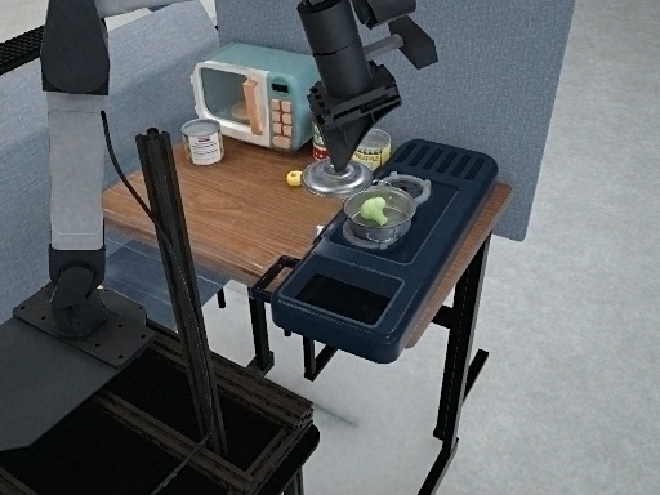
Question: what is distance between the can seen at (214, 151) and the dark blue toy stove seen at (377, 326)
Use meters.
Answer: 0.511 metres

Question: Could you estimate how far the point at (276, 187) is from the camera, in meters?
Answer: 1.072 metres

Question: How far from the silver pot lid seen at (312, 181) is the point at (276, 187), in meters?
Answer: 0.259 metres

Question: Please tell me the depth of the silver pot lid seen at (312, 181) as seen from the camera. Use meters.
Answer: 0.822 metres

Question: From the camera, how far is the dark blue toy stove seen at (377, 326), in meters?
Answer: 0.758 metres

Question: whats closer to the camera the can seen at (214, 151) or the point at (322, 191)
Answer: the point at (322, 191)

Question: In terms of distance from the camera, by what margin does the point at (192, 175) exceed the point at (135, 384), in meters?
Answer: 0.237 metres

